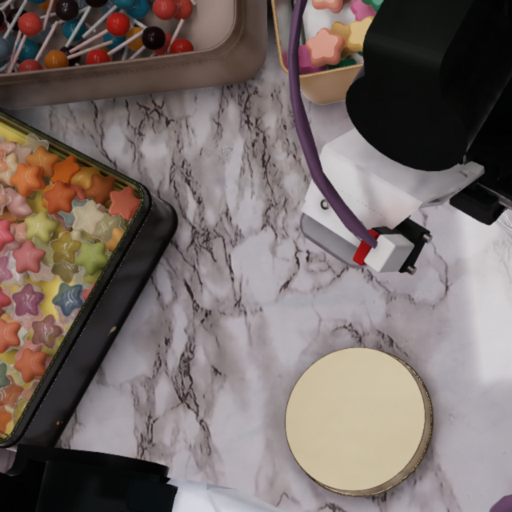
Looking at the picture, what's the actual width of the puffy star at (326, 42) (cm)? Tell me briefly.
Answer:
In reality, the puffy star at (326, 42) is 2.2 centimetres wide.
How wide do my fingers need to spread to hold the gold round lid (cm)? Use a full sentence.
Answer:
The physical width of the gold round lid comes out to 8.4 centimetres.
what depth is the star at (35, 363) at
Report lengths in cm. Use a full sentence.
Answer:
From the look of it, the star at (35, 363) is 118.7 centimetres from the camera.
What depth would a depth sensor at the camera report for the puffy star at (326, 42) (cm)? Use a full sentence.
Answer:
From the look of it, the puffy star at (326, 42) is 118.6 centimetres from the camera.
